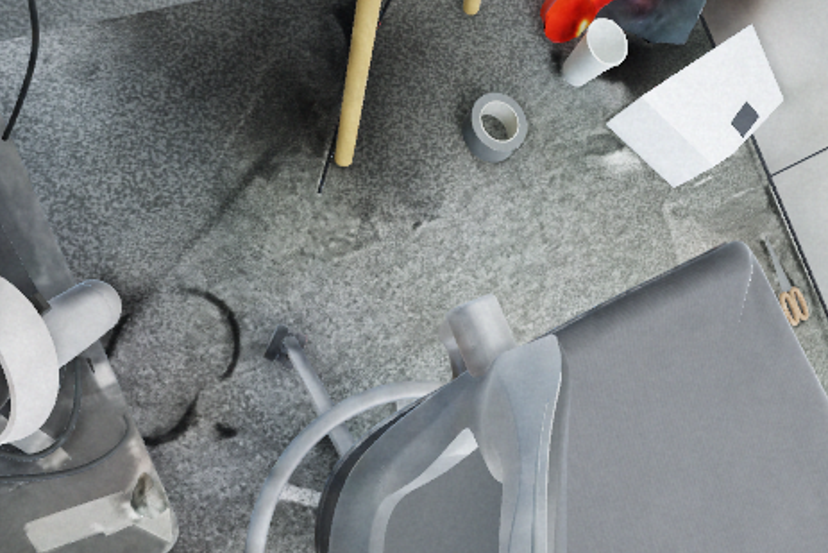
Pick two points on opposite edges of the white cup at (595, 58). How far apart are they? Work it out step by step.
Real span ≈ 13.3 cm
Endpoints: (577, 85), (618, 25)
Apparent span = √((618 − 577)² + (85 − 25)²) = 73 px
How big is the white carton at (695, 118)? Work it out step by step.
Real span ≈ 31.3 cm
Endpoints: (640, 156), (770, 69)
Apparent span = √((770 − 640)² + (156 − 69)²) = 156 px
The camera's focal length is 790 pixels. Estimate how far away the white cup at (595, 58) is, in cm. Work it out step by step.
Depth = focal length × real span / apparent span = 790 × 13.3 / 73 = 143.9 cm
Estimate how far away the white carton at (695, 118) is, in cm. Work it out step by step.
Depth = focal length × real span / apparent span = 790 × 31.3 / 156 = 158.5 cm
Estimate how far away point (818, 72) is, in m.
1.530
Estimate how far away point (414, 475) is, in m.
0.403
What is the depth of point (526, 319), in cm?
147.5
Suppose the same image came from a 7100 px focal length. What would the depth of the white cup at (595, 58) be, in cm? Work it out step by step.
Depth = focal length × real span / apparent span = 7100 × 13.3 / 73 = 1293.6 cm
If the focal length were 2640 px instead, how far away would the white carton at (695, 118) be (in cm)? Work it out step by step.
Depth = focal length × real span / apparent span = 2640 × 31.3 / 156 = 529.7 cm
